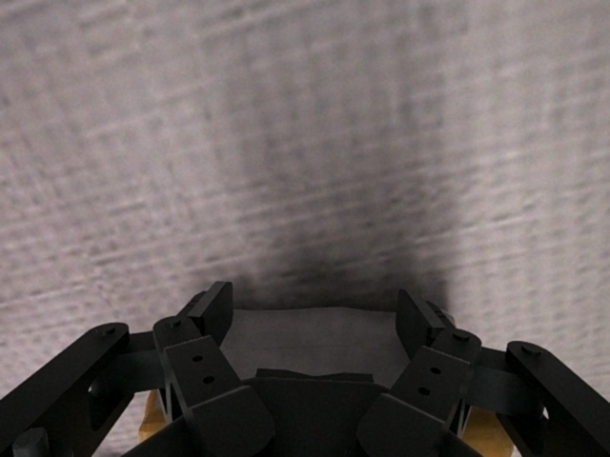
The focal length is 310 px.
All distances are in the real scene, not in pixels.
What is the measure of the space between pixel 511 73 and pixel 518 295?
0.11 meters

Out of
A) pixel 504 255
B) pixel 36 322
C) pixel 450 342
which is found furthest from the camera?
pixel 36 322

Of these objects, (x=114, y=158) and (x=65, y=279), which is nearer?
(x=114, y=158)

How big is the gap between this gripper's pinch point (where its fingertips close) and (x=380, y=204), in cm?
5.6

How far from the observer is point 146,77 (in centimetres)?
12.9

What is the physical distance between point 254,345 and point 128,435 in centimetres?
16.3

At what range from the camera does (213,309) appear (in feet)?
0.39

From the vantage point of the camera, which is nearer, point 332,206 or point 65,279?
point 332,206

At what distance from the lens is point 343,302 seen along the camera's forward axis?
0.563ft

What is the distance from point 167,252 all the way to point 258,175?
6.5 cm

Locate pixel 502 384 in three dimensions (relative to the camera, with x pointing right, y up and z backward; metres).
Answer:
(0.059, -0.046, -0.092)

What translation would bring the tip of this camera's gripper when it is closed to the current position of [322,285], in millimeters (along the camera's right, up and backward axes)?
(5, 5, -17)

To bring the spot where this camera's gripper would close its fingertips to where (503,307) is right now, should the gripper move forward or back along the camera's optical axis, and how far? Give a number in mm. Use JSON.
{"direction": "forward", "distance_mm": 19}

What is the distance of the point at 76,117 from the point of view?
13.6 centimetres

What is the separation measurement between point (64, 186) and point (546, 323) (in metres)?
0.26

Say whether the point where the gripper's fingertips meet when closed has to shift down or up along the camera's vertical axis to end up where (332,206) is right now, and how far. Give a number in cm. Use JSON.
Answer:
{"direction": "up", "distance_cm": 4.6}

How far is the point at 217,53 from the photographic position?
0.12 m

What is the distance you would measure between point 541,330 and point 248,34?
0.693ft

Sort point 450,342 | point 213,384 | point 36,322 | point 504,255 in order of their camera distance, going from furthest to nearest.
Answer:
point 36,322 > point 504,255 > point 450,342 > point 213,384

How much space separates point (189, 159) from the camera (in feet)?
0.47

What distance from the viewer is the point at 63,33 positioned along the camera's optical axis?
0.405 ft

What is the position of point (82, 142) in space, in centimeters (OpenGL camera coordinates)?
(-10.1, 3.9, -14.1)

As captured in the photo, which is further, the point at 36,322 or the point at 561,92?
the point at 36,322

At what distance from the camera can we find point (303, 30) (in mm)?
120

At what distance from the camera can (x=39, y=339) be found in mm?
191

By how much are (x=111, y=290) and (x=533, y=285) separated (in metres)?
0.23

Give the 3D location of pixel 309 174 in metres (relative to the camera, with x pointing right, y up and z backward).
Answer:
(0.002, 0.025, -0.143)
